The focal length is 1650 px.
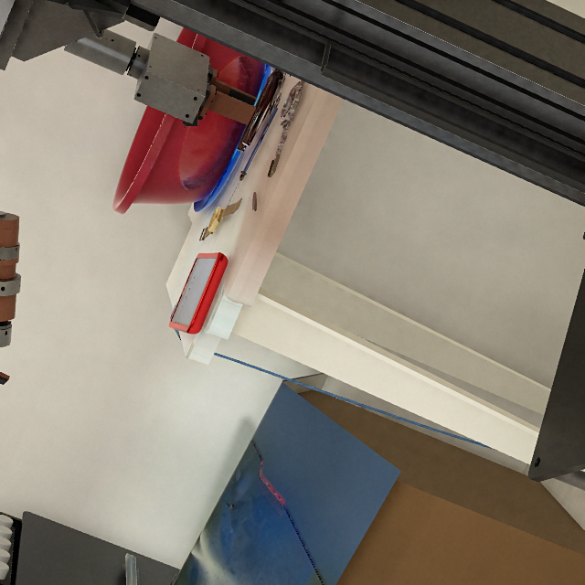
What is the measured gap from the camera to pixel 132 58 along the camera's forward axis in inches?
85.32

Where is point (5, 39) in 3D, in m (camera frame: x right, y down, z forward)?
(-0.275, -0.242, 1.582)

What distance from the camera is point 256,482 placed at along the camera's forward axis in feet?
8.07

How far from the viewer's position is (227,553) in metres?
2.46

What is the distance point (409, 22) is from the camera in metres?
1.40

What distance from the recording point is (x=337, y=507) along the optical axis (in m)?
2.31

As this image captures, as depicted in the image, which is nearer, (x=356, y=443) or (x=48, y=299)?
(x=356, y=443)

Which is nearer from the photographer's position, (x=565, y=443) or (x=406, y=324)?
(x=565, y=443)

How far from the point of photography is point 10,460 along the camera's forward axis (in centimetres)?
275.9

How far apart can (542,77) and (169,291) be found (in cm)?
119.0

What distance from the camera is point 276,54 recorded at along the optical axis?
1.45 metres

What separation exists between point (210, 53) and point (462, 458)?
0.81m

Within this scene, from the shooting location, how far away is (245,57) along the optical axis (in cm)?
238.1

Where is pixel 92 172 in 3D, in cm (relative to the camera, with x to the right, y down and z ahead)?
(-32.4, -19.5, 268.4)

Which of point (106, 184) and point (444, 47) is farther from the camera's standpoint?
point (106, 184)

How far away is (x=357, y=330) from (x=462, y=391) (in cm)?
51.1

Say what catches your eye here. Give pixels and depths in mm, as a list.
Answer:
- tablet (191, 318): 2123 mm
- brown handled pliers (243, 142): 2262 mm
- gold watch (217, 220): 2305 mm
- silver watch (286, 111): 2090 mm

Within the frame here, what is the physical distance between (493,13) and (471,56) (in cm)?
4.6
